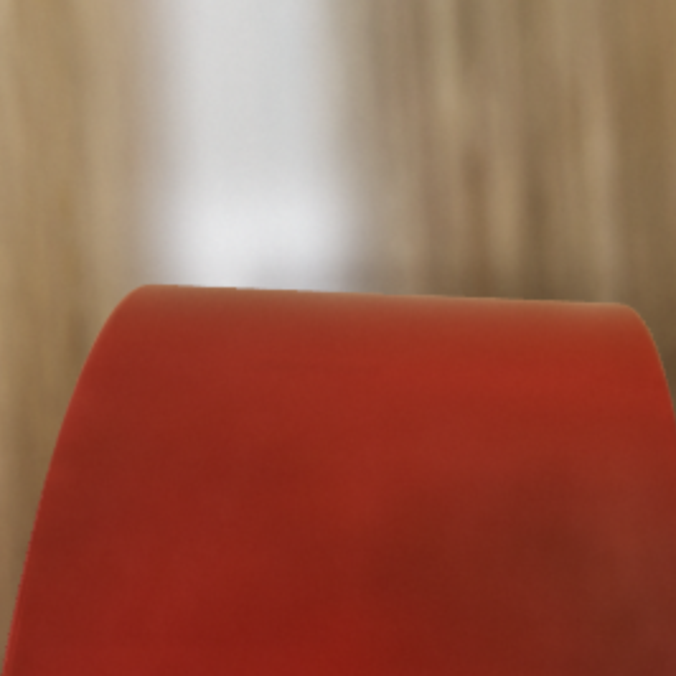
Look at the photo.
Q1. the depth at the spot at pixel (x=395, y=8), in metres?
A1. 0.166m

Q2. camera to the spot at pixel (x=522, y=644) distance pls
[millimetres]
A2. 87mm

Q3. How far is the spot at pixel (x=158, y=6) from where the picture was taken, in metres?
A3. 0.168m

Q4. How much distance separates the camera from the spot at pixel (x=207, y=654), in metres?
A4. 0.087m

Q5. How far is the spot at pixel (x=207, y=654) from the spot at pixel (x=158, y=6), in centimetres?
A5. 9.8cm

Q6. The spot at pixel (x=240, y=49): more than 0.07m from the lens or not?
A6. yes

